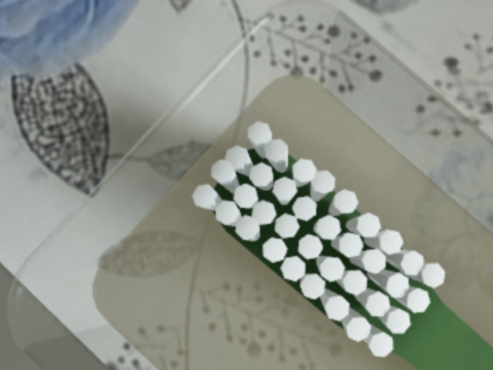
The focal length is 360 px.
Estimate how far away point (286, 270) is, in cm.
9.2
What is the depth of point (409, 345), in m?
0.11
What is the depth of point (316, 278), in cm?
9.2
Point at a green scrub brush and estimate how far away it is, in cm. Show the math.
Pixel: (351, 291)
Edges: (365, 343), (432, 264)
Size in the image = √((432 - 365)² + (343 - 264)²) = 104 px
Actual size ≈ 2.6 cm
Depth = focal length × actual size / size in the image = 360 × 2.6 / 104 = 9.0 cm
